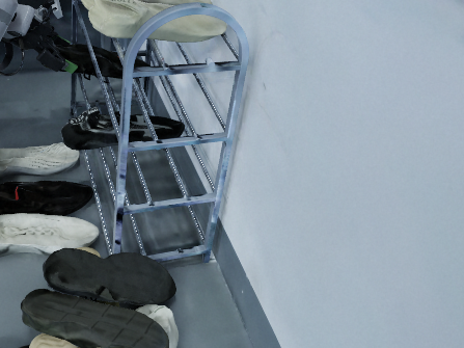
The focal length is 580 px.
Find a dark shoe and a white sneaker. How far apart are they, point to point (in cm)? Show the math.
Dark shoe: pixel (125, 325), depth ≈ 104.0 cm
White sneaker: pixel (28, 161), depth ≈ 140.4 cm
Gap in the image plane ≈ 39.5 cm
Depth gap = 140.4 − 104.0 = 36.4 cm
Straight-line distance = √(gap in the image plane² + depth gap²) = √(39.5² + 36.4²) = 53.7 cm
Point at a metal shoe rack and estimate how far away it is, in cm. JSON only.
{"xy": [163, 19], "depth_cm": 89.5}
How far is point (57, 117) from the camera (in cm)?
162.8
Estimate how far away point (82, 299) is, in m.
1.081
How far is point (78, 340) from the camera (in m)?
1.015
